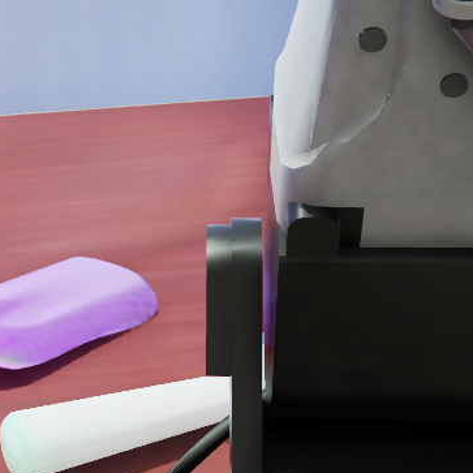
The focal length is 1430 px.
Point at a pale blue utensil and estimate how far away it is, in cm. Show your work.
Pixel: (97, 438)
Opposite edges: (111, 393), (122, 450)
Size in the image = √((122 − 111)² + (450 − 393)²) = 58 px
Physical size ≈ 2.1 cm
Depth = focal length × physical size / size in the image = 1430 × 2.1 / 58 = 51.8 cm
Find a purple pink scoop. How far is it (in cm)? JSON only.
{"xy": [76, 305], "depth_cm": 59.7}
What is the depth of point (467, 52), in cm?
27.0
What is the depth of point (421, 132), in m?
0.282
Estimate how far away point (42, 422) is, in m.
0.491
